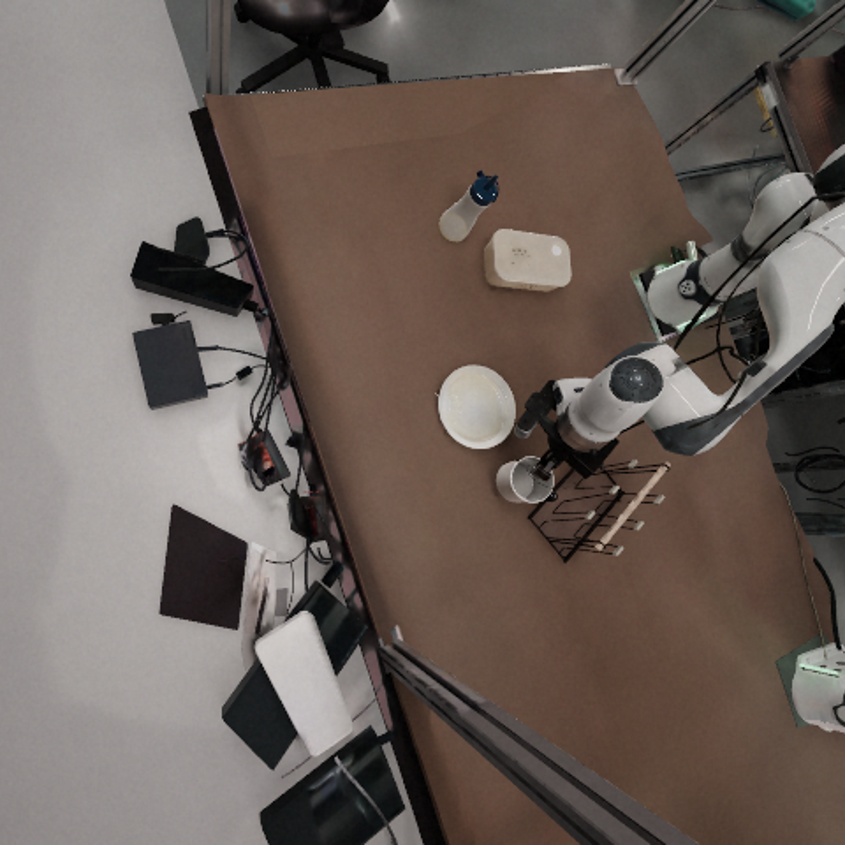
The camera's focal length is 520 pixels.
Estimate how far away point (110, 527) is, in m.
0.933
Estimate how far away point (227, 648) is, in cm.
95.6
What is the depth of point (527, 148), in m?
1.308
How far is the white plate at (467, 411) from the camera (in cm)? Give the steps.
True span ≈ 18.3 cm
Opposite edges: (477, 366), (477, 448)
Span in the image = 448 - 366 = 82 px
Distance from the camera = focal length × true span / span in the image = 520 × 18.3 / 82 = 116.0 cm
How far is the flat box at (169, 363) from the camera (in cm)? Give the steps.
True span ≈ 15.2 cm
Opposite edges: (161, 325), (179, 404)
Span in the image = √((179 - 161)² + (404 - 325)²) = 81 px
Distance from the camera = focal length × true span / span in the image = 520 × 15.2 / 81 = 97.6 cm
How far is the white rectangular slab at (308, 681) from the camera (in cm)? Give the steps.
True span ≈ 22.5 cm
Opposite edges: (280, 625), (337, 740)
Span in the image = √((337 - 280)² + (740 - 625)²) = 128 px
Distance from the camera = focal length × true span / span in the image = 520 × 22.5 / 128 = 91.4 cm
